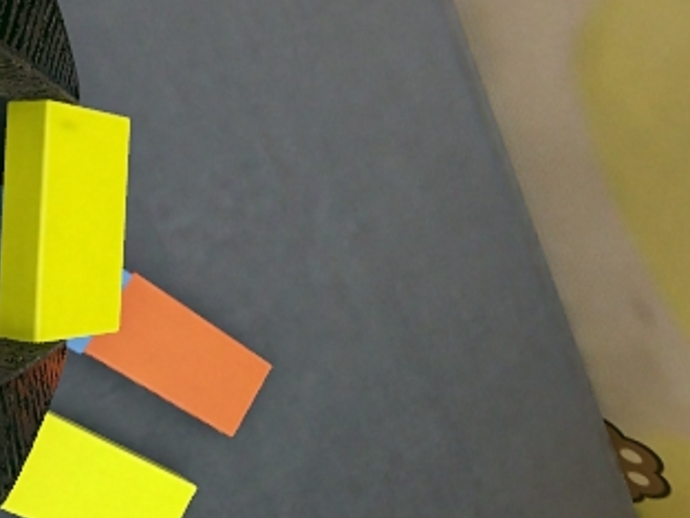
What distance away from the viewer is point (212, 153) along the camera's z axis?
25.9cm

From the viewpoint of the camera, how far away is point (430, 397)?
0.336 m

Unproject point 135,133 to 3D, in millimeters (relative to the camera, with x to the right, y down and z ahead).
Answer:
(-69, -42, 241)

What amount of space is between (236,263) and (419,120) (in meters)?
0.108

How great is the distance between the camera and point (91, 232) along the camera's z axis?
185mm

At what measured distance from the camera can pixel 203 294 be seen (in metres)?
0.261

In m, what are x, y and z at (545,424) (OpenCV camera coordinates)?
(0.104, 0.085, 0.390)

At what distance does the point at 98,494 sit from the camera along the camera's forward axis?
0.228 m

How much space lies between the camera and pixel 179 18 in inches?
9.76

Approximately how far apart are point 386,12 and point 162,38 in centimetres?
10.3

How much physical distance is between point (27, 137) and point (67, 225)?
0.89 inches

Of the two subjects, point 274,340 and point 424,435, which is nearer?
point 274,340

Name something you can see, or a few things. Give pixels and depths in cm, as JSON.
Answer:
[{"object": "red-orange block", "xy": [188, 342], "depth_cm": 24.3}, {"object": "yellow block", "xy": [69, 203], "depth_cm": 17.8}]

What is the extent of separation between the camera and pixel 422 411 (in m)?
0.333

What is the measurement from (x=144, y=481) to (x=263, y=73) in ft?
0.483

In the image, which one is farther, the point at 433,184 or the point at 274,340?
the point at 433,184

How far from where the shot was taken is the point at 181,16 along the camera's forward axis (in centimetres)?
24.8
